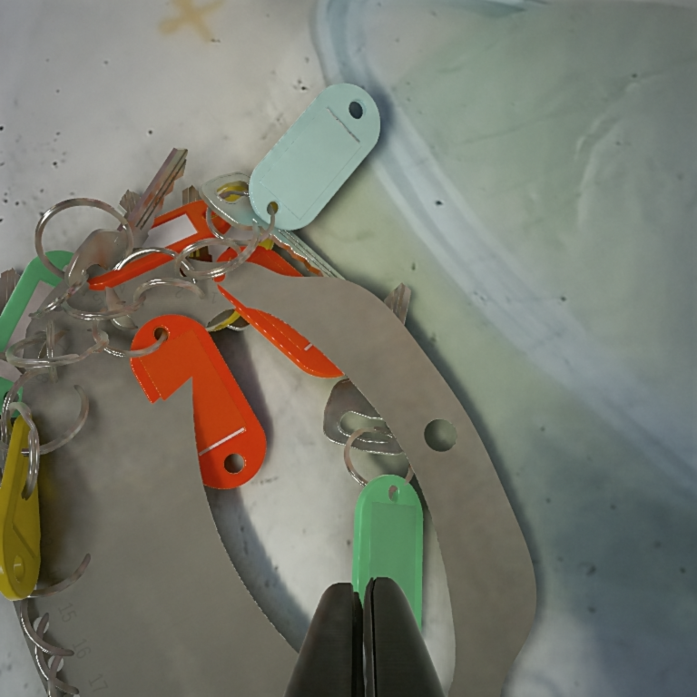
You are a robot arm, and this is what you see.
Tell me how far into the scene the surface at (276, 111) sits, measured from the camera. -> 8.5 inches.
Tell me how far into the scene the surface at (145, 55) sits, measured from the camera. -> 8.8 inches.
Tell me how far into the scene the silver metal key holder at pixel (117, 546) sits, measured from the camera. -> 6.6 inches.
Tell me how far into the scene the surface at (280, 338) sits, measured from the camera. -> 7.2 inches.
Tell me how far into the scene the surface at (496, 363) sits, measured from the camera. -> 7.5 inches.
